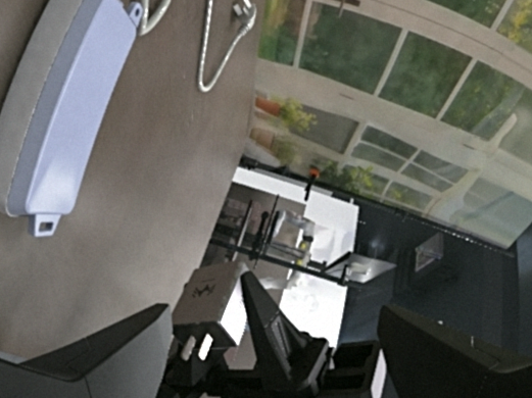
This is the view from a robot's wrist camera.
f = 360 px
| the power strip seen at (74, 103) offset from fingertips | 3.4 inches to the left / 2.9 inches up / 1.9 inches forward. |
| distance, fingertips to the silver charger adapter | 4.1 inches. |
| Up/down (gripper camera) from the tool axis to the surface at (136, 53) | Up. |
| the surface at (61, 306) horizontal side vs hand | Left. |
| the surface at (136, 53) lateral displacement from the gripper axis | 3.7 inches to the left. |
